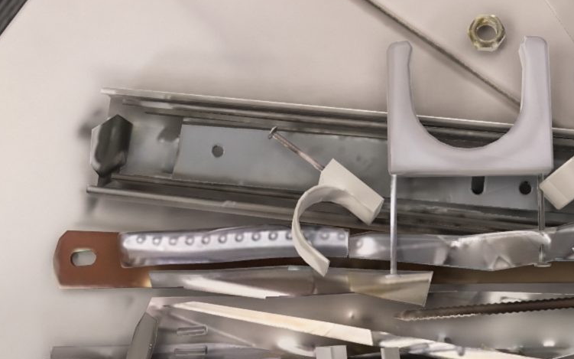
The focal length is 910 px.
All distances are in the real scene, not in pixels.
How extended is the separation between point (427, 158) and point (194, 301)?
107 mm

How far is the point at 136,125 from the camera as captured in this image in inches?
14.36

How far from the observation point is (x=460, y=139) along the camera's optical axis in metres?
0.336

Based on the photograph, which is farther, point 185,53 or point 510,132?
point 185,53

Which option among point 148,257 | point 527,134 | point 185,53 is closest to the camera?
point 527,134

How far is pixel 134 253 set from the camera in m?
0.342

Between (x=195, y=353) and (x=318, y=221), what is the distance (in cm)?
6.8

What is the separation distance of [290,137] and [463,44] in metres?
0.076

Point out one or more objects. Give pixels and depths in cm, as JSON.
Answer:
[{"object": "white plastic clip", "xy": [336, 184], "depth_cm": 32.3}, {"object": "shiny metal strip", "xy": [426, 348], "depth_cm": 32.2}]

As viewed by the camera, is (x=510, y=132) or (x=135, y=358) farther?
(x=135, y=358)

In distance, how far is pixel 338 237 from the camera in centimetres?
32.4

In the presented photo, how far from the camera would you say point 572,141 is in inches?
12.77

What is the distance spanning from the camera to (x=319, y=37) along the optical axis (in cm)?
36.4

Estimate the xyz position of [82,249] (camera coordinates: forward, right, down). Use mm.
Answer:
(364, -82, 28)

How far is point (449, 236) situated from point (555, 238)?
0.118ft

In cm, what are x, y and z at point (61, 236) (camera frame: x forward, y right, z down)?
(36.7, -9.1, 2.3)

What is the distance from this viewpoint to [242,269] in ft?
1.125

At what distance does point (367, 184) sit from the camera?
1.097 feet
